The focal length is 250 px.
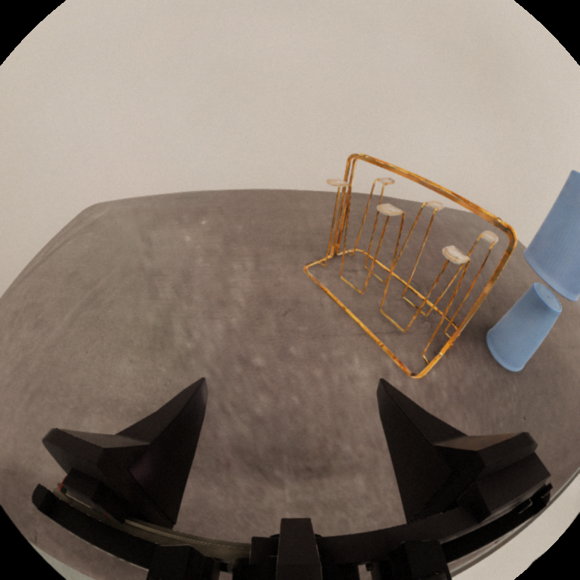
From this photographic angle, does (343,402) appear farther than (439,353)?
No

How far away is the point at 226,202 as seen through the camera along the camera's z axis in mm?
563

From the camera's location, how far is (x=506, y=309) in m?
0.338

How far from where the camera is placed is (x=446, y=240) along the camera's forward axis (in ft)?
1.652

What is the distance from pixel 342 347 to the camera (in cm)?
27.6

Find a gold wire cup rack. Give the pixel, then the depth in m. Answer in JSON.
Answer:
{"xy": [458, 255], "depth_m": 0.175}

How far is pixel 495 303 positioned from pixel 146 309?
0.560 meters

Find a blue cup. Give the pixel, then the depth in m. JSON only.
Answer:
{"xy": [522, 325], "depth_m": 0.222}

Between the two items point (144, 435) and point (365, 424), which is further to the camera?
point (365, 424)

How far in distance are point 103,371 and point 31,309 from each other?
24.2 centimetres

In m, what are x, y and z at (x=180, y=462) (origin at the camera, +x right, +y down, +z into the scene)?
(-0.045, 0.071, 0.080)

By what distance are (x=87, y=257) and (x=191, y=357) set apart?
1.122ft

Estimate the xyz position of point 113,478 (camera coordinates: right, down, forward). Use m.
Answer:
(-0.048, 0.052, 0.043)

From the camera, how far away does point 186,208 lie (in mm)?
532

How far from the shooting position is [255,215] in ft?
1.674

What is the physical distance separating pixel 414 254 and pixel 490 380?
27.2cm

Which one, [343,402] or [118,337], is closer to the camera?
[343,402]

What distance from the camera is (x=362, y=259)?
1.347ft

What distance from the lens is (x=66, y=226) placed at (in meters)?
0.480
